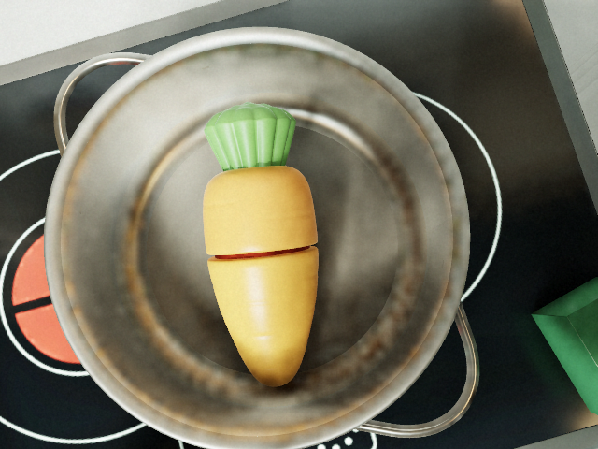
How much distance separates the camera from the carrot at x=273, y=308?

about 20.2cm

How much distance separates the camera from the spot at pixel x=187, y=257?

about 24.0cm

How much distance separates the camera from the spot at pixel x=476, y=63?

about 24.3cm

